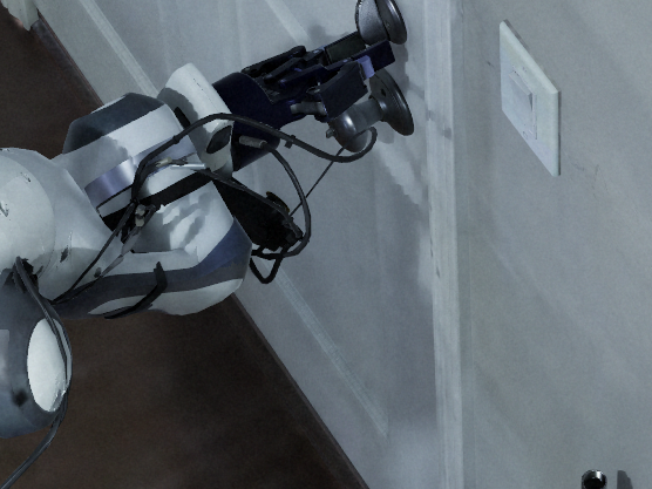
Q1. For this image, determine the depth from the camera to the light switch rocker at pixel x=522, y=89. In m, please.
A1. 3.26

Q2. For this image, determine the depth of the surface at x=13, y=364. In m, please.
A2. 2.96

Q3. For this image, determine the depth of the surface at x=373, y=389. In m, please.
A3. 4.28

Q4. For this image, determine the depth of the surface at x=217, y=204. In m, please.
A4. 3.35

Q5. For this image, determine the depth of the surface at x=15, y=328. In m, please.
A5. 2.97

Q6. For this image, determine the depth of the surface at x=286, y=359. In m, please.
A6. 4.54

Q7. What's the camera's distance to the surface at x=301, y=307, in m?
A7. 4.39

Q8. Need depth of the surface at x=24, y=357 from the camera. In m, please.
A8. 2.96

